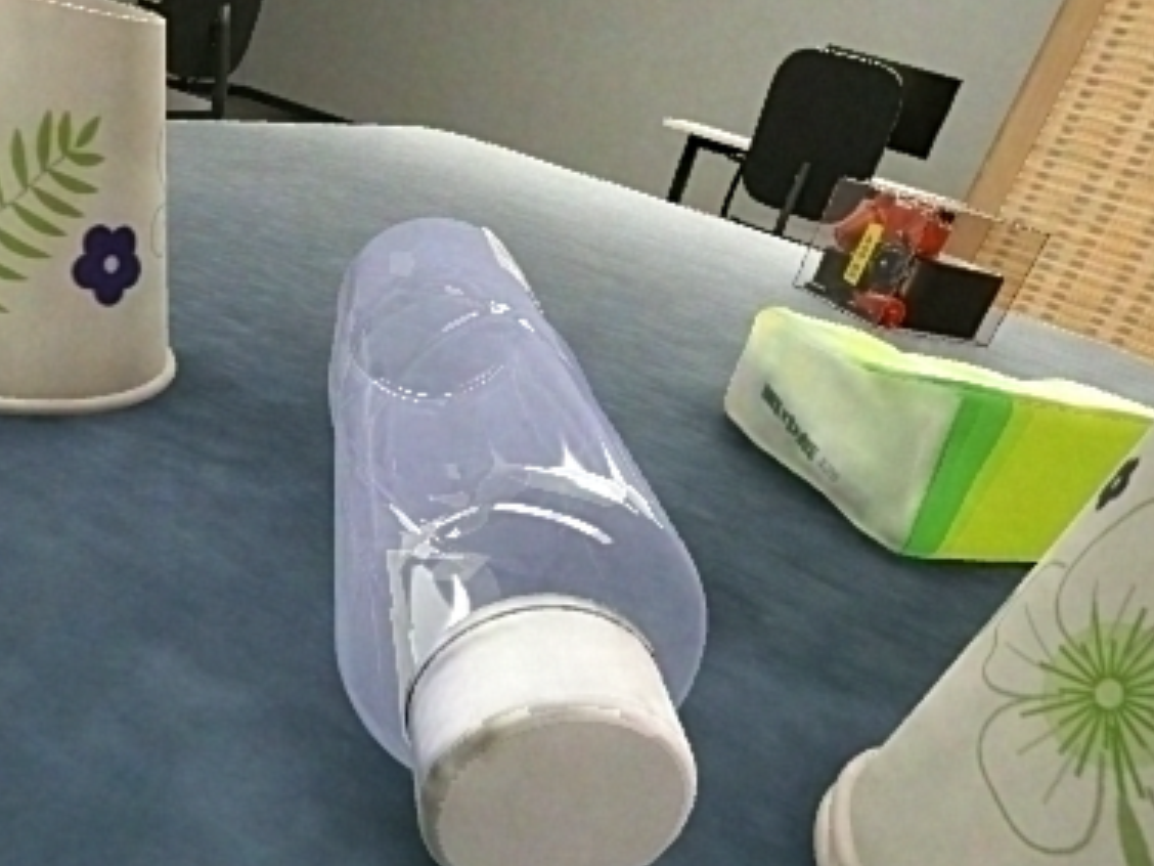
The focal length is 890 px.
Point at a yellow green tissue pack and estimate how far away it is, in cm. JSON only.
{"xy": [949, 422], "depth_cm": 24.0}
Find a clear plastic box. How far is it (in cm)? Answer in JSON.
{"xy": [867, 268], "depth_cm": 58.0}
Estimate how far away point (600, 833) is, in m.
0.101
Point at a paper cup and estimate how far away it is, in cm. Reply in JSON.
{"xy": [72, 290], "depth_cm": 19.4}
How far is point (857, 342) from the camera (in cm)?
28.5
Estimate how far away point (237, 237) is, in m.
0.372
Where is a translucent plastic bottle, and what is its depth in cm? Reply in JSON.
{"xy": [489, 403], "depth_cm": 13.3}
